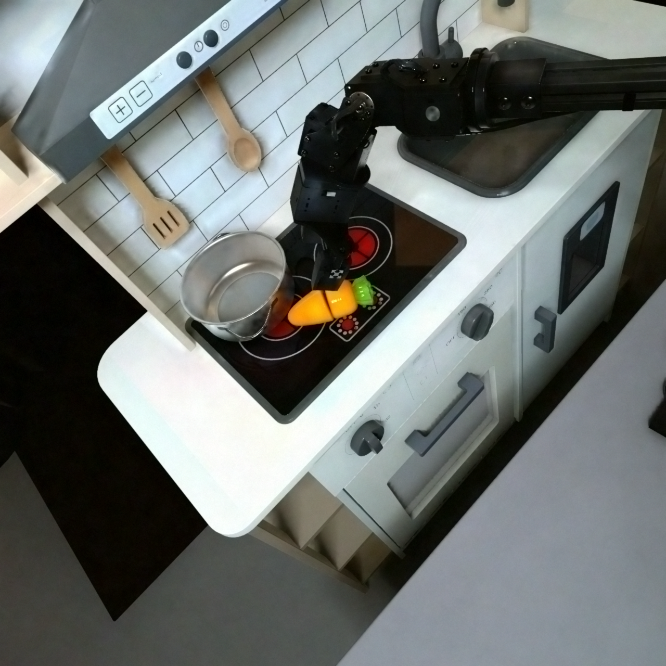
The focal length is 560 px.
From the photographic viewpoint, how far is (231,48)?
548 millimetres

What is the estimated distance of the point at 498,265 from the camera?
22.63 inches

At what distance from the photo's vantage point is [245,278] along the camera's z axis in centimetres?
65.0

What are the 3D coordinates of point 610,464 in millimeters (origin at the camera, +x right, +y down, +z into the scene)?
(274, 130, 556)

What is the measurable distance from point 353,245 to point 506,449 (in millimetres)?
694

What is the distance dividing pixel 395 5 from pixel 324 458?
0.522 meters

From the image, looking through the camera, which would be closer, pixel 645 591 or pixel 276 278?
pixel 645 591

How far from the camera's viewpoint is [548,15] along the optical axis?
2.441 ft

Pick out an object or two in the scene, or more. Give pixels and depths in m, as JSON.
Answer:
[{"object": "oven knob", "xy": [482, 322], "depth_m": 0.607}, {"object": "wooden slotted spatula", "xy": [157, 206], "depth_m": 0.558}, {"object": "silver metal pot", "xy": [225, 299], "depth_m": 0.643}, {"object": "toy carrot", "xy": [316, 308], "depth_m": 0.560}, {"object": "wooden spoon", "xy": [245, 157], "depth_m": 0.603}, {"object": "tap spout", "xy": [433, 50], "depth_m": 0.682}]

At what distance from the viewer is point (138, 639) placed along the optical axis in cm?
103.6

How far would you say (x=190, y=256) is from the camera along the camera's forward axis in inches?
25.47

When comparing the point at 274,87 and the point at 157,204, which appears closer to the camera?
the point at 157,204

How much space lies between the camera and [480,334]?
61.2 cm

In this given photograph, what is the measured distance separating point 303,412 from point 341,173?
23.7cm

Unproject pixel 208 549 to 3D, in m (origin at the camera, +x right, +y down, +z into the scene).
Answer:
(-0.240, 0.417, 1.086)

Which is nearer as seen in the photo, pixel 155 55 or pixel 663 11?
pixel 155 55

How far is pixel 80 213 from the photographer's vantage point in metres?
0.533

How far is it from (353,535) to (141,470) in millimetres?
586
